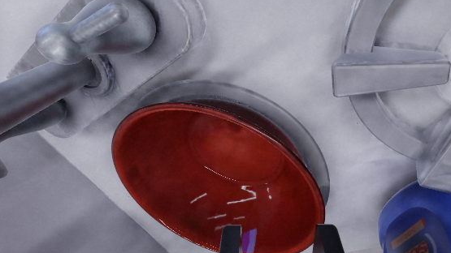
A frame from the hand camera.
the toy tap knob located at (x=127, y=21) span across (inches) = 0.9
length estimate for the toy tap knob located at (x=127, y=21) (inches) = 1.9
estimated depth of the red bowl located at (x=181, y=147) (inches) = 9.4
